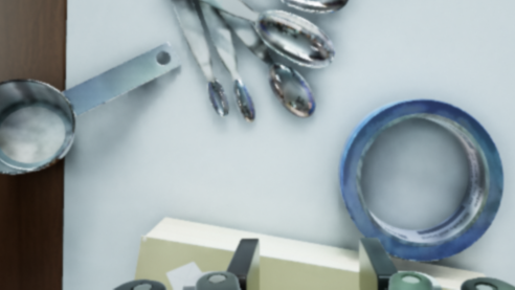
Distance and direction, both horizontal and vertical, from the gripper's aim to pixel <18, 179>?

left by 18.7 centimeters / up by 1.5 centimeters

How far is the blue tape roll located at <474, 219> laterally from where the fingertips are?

right by 9.7 centimeters

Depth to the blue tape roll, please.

22.8 centimeters

